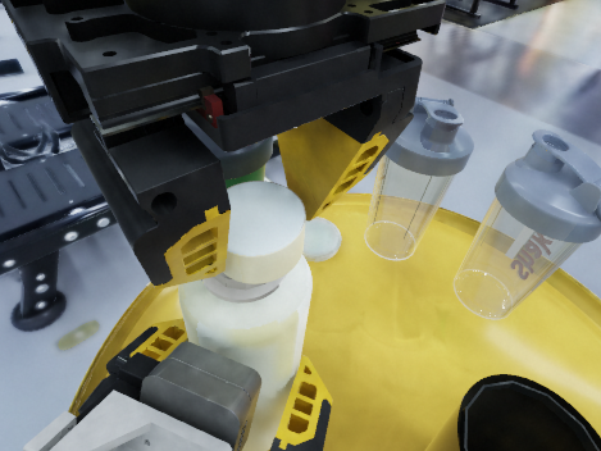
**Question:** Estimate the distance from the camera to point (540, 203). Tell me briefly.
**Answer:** Around 11.5 inches.

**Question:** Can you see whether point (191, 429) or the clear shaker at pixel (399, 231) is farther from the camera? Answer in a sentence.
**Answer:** That would be the clear shaker at pixel (399, 231).

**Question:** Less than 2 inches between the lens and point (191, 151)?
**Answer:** No.

